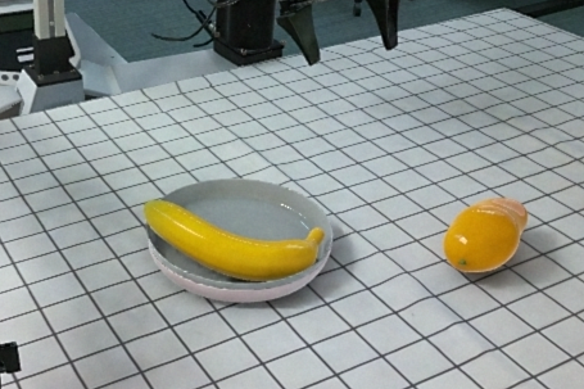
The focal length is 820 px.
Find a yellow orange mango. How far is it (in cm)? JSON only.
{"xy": [481, 242], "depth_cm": 76.1}
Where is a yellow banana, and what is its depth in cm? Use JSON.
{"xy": [186, 225], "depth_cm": 77.6}
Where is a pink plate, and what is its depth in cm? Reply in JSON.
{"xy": [285, 290], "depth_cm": 75.5}
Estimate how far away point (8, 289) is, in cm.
78.0
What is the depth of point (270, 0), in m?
1.20
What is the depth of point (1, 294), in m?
0.77
